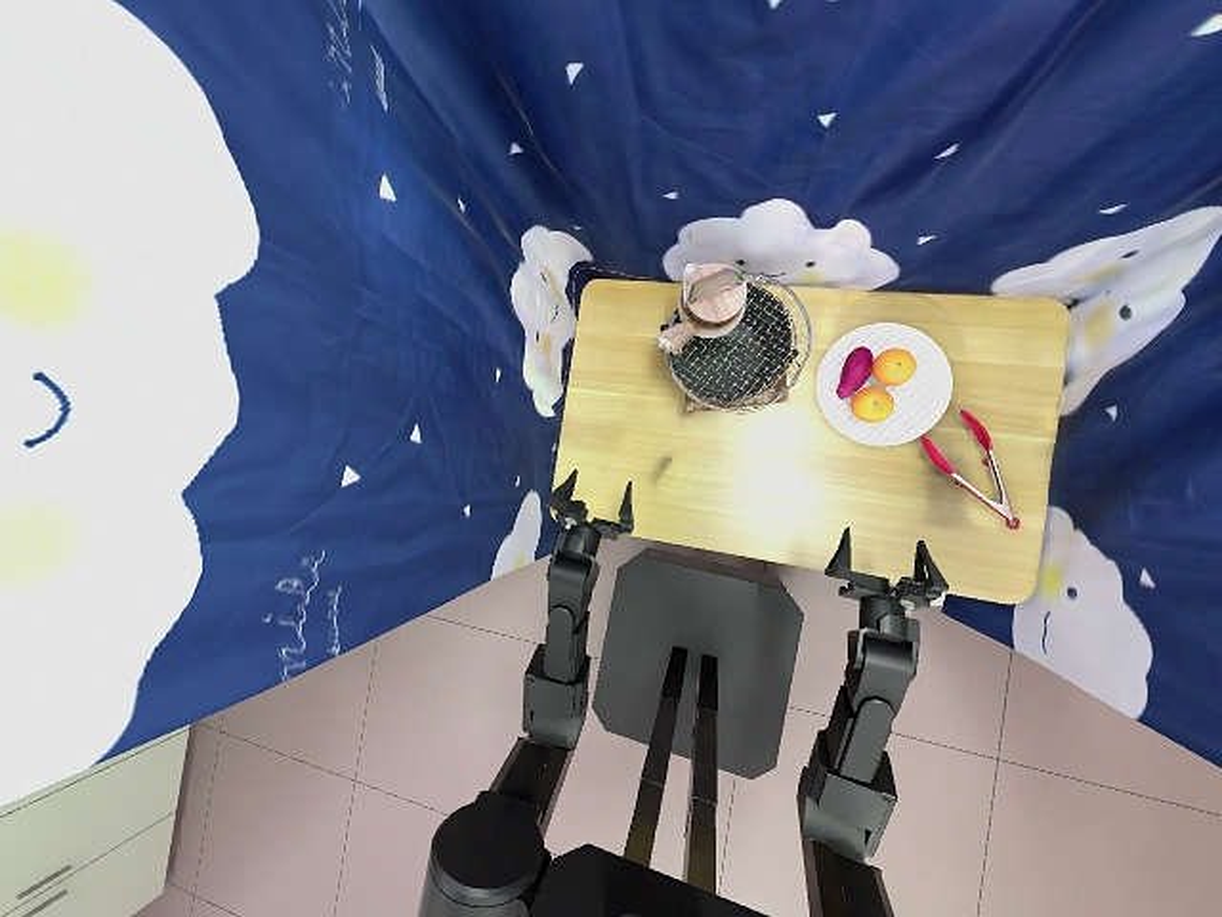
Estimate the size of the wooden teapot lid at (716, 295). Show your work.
Real span ≈ 10.0 cm
Opposite edges: (716, 263), (716, 324)
Span in pixels = 324 - 263 = 61 px
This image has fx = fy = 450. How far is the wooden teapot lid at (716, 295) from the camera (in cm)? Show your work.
Depth = focal length * real span / span in pixels = 450 * 10.0 / 61 = 73.8 cm
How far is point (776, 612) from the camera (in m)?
1.41
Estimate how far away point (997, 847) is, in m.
1.46
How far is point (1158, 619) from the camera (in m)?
0.62
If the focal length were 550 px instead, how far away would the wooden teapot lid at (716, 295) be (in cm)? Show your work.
Depth = focal length * real span / span in pixels = 550 * 10.0 / 61 = 90.2 cm
